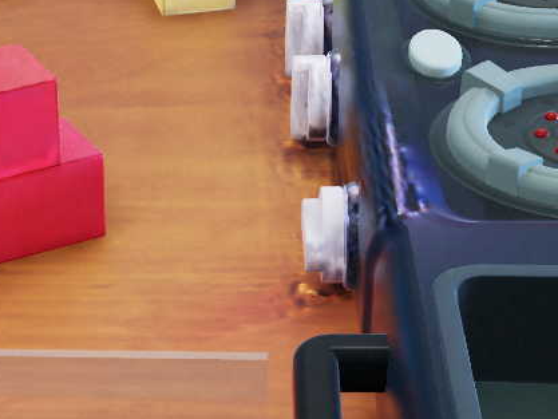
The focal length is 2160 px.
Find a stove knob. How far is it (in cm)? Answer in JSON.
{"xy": [319, 214], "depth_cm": 64.5}
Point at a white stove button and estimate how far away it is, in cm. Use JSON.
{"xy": [426, 51], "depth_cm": 69.0}
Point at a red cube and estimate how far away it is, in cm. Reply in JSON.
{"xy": [6, 106], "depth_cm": 64.5}
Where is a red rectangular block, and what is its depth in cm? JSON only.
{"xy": [52, 217], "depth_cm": 67.1}
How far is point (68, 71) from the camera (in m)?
0.789
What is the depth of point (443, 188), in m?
0.621
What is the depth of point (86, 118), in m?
0.755
